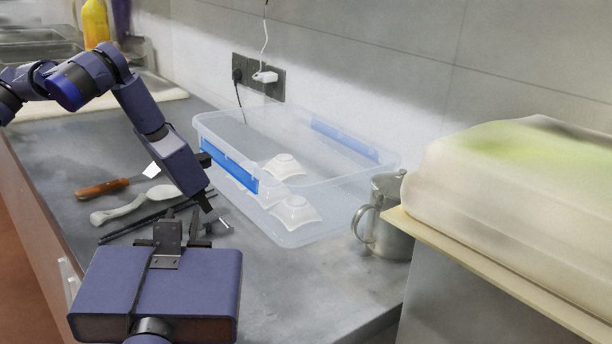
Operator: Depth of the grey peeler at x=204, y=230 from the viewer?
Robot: Approximately 853 millimeters.
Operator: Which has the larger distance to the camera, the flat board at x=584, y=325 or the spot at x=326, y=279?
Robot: The spot at x=326, y=279.
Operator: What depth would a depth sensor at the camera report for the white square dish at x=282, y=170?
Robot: Approximately 1071 millimeters.
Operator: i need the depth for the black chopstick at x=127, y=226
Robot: Approximately 857 millimeters.
